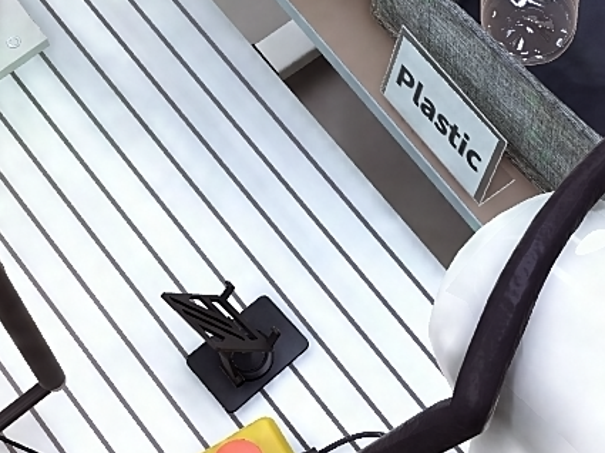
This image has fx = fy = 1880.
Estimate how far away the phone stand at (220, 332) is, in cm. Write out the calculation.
Real size ≈ 8.2 cm
Edge pixels: (186, 363), (264, 295)
Apparent size = √((264 - 186)² + (363 - 295)²) = 103 px
Distance = focal length × real size / apparent size = 1880 × 8.2 / 103 = 149.7 cm
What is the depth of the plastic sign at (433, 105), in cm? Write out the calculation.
Real size ≈ 12.9 cm
Edge pixels: (391, 56), (505, 187)
Apparent size = √((505 - 391)² + (187 - 56)²) = 174 px
Distance = focal length × real size / apparent size = 1880 × 12.9 / 174 = 139.4 cm
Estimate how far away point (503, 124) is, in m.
1.385
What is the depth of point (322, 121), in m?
2.386
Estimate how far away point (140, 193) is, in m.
1.562
